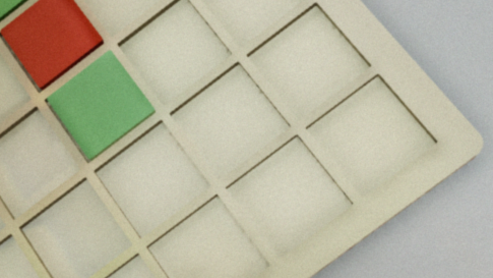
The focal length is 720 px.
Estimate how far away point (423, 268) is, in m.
0.201
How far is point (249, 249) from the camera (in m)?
0.209
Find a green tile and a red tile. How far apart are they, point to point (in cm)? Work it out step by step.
Green tile: pixel (104, 100), depth ≈ 22.2 cm
Red tile: pixel (57, 48), depth ≈ 22.9 cm
Difference across the image ≈ 2.3 cm
Depth difference = 22.9 − 22.2 = 0.7 cm
Total distance = √(difference across the image² + depth difference²) = √(2.3² + 0.7²) = 2.4 cm
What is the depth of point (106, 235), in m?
0.219
